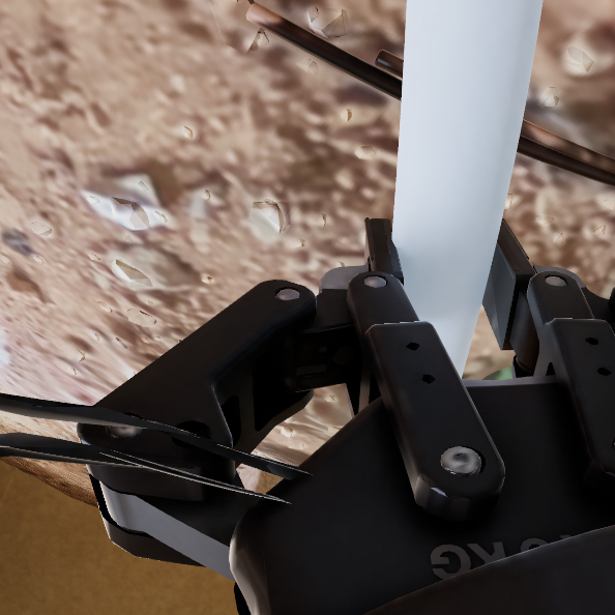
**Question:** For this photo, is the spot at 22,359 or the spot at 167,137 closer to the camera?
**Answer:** The spot at 167,137

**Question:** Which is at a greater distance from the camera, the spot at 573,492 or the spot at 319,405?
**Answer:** The spot at 319,405

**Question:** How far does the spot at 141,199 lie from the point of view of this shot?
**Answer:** 16.8 inches

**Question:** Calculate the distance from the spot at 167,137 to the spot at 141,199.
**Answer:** 2.6 inches

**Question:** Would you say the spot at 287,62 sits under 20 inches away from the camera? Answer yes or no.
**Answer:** Yes

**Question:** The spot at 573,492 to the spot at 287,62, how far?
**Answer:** 11.4 inches

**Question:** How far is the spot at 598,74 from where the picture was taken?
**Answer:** 10.3 inches

